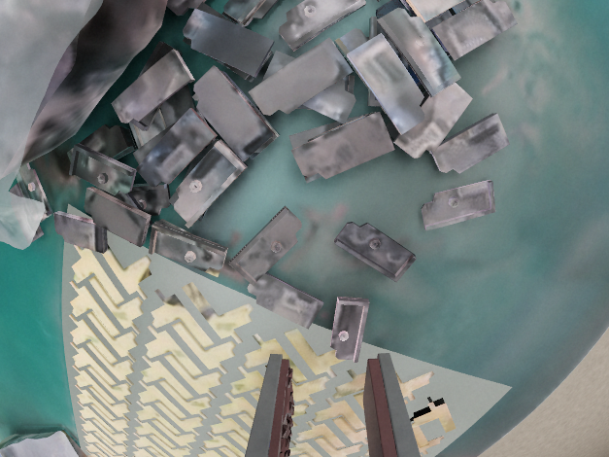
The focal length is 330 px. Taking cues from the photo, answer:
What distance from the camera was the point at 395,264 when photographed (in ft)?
0.283

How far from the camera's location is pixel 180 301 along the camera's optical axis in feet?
0.310

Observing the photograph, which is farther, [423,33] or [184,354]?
[184,354]

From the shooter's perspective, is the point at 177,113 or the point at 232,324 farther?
the point at 232,324

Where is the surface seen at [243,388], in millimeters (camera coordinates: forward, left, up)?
(107, 23, -57)

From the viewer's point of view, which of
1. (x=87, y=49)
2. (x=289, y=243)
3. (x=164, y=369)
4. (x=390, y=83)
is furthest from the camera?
(x=164, y=369)

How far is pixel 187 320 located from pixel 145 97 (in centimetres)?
6.7

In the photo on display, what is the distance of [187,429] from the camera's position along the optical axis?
120 mm

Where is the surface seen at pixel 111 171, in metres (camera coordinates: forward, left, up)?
(0.075, 0.051, 0.015)

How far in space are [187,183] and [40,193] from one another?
6.2 centimetres

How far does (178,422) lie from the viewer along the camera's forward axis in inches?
4.69

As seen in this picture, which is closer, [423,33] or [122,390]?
[423,33]

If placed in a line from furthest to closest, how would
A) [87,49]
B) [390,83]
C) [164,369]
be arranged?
[164,369] → [390,83] → [87,49]

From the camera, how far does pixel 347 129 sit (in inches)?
2.65

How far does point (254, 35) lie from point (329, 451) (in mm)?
153

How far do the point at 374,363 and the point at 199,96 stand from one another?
3.18 inches

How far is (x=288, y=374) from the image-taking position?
84 mm

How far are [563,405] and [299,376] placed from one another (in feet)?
6.216

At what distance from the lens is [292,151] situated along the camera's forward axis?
0.229 feet

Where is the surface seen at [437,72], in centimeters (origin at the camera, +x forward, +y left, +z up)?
(6.2, -2.9, 3.5)

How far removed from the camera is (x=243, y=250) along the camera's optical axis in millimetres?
83

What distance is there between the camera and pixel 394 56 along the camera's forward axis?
61mm
